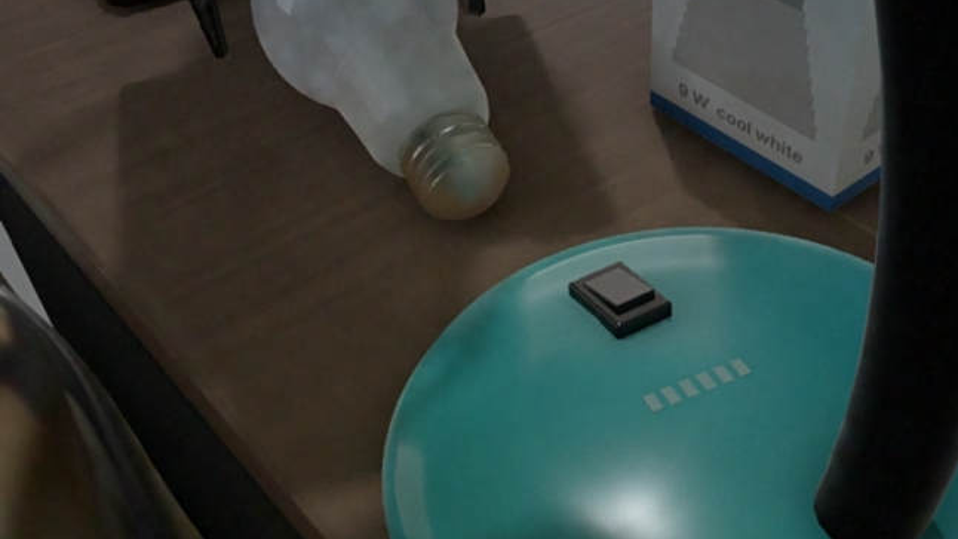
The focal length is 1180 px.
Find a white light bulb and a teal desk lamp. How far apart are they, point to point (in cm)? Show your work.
White light bulb: pixel (372, 60), depth ~ 30.5 cm
Teal desk lamp: pixel (722, 407), depth ~ 22.9 cm
Difference across the image ~ 12.2 cm
Depth difference = 30.5 - 22.9 = 7.6 cm
Straight-line distance = sqrt(difference across the image**2 + depth difference**2) = sqrt(12.2**2 + 7.6**2) = 14.4 cm
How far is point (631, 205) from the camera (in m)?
0.317
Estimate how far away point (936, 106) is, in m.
0.141
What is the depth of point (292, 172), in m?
0.330
